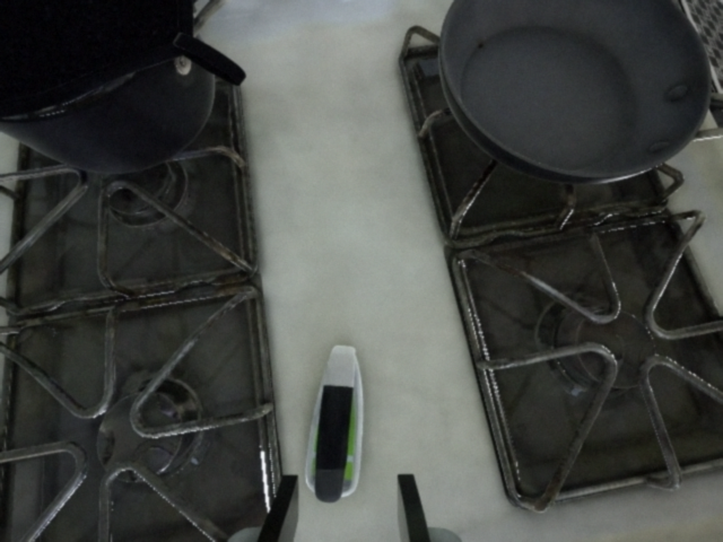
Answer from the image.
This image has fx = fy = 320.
> Straight-line distance, the white green brush at (337, 444) to the black saucepan at (154, 96)?
256 millimeters
> Would you say the white green brush at (337, 444) lies more than 80 millimeters from where the camera is? Write 1 for yes and 0 for no.
1
> Which is closest to the camera between the burner grate at (251, 269) and the black saucepan at (154, 96)?
The black saucepan
